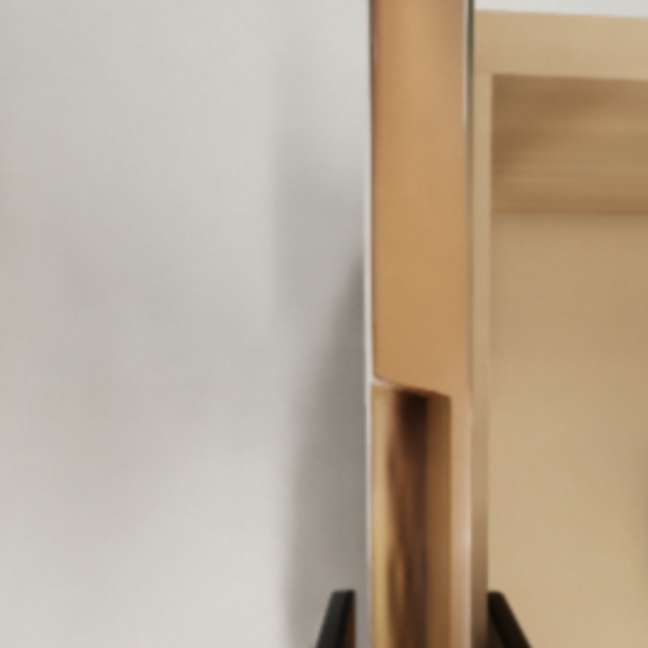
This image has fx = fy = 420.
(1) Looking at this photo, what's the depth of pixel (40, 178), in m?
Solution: Roughly 0.260 m.
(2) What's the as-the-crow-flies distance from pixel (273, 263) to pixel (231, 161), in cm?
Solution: approx 5.4 cm
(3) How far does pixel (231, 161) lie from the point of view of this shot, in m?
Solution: Around 0.251 m.
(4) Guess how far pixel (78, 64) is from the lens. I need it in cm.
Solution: I'd estimate 26.8 cm.
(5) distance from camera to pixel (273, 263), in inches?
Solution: Estimated at 9.4 in.
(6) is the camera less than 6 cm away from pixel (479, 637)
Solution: No
